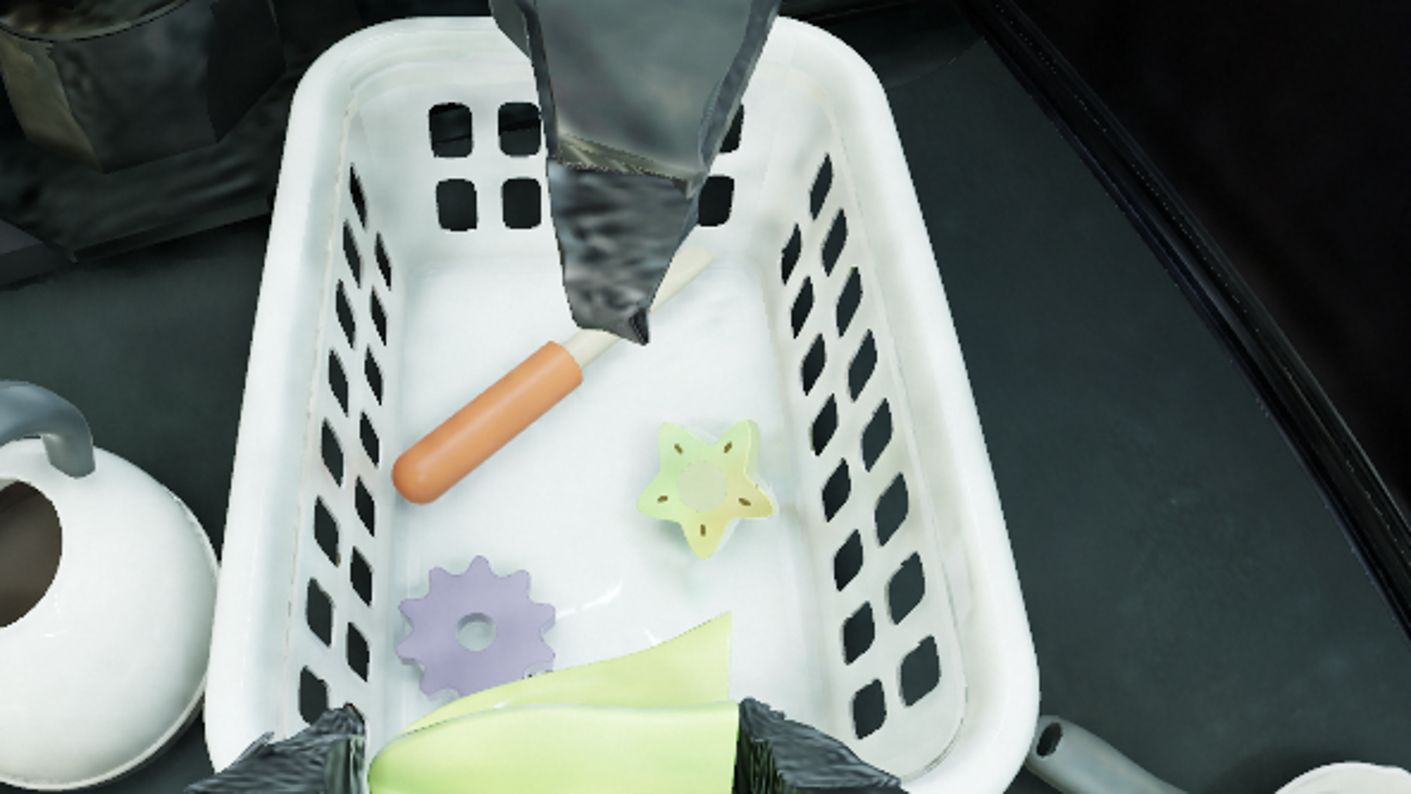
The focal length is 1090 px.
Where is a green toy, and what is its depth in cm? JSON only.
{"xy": [699, 461], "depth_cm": 35.4}
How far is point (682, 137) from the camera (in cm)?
9.4
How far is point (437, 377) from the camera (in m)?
0.41
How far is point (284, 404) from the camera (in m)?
0.28
